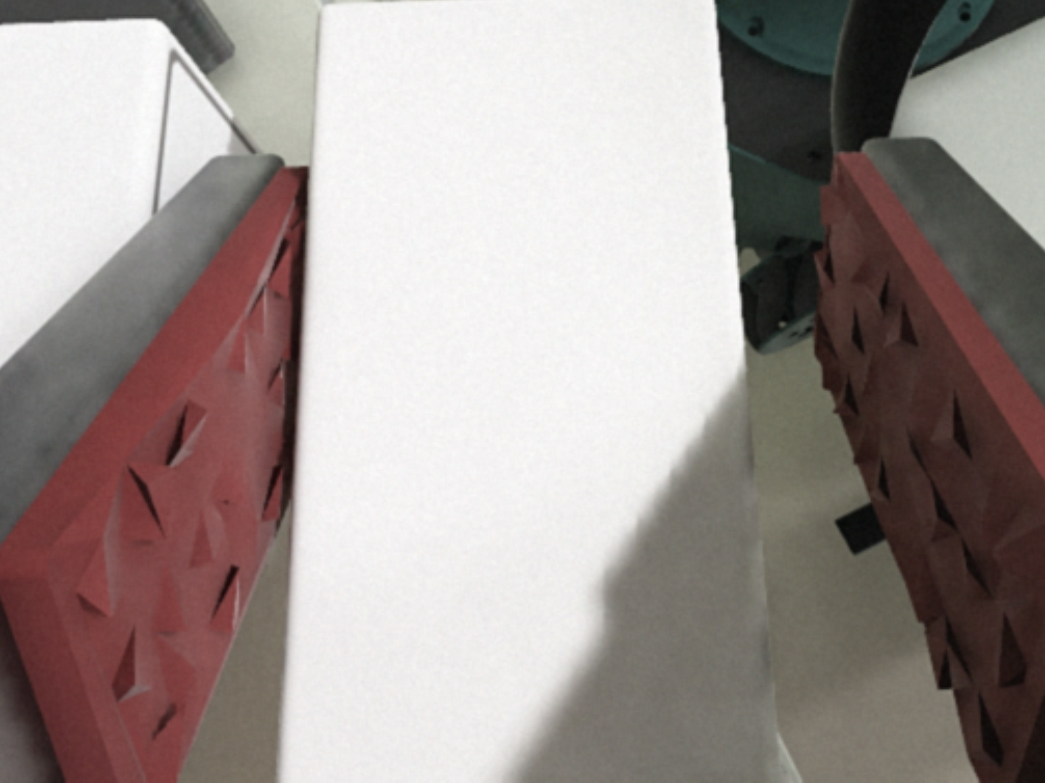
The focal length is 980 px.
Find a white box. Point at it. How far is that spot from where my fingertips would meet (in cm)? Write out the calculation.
Where the fingertips would meet: at (576, 259), depth ≈ 7.4 cm
White box: at (480, 202), depth ≈ 6.4 cm
Ahead = object depth - fingertip depth = 6.4 - 7.4 = -1.0 cm
Right of the fingertips ≈ -0.6 cm
Down from the fingertips ≈ -0.3 cm
Straight-line distance = √(ahead² + right² + down²) = √((-1.0)² + (-0.6)² + (-0.3)²) = 1.2 cm
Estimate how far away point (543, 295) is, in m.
0.062
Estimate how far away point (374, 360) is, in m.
0.061
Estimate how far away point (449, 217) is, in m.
0.063
